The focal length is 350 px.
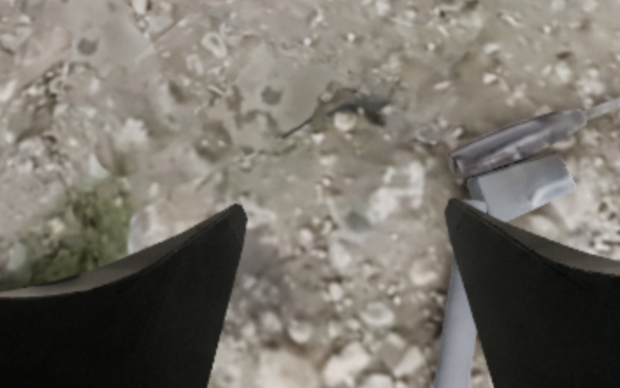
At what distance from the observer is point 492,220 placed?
0.342 ft

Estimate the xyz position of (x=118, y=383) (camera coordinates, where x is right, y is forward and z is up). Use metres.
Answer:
(-0.036, 0.082, -0.038)

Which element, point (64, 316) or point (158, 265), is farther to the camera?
point (158, 265)

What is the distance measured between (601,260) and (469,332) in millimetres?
190

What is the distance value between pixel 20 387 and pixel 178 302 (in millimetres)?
43

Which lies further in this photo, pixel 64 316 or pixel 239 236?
pixel 239 236

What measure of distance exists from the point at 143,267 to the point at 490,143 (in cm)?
23.6

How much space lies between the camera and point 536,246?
81 millimetres

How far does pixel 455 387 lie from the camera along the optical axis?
0.760 feet

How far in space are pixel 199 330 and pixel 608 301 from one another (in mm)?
107

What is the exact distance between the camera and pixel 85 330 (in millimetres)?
72

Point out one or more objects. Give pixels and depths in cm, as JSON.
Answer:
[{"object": "screwdriver", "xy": [536, 137], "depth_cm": 23.1}]

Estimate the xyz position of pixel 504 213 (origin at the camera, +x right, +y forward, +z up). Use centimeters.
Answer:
(14.5, 23.0, -1.3)

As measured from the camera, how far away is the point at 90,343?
74mm

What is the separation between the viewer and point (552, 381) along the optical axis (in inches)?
2.96

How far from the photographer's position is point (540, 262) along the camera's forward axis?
7.5 cm

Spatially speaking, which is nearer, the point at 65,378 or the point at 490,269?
the point at 65,378

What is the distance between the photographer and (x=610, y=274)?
5.4 centimetres
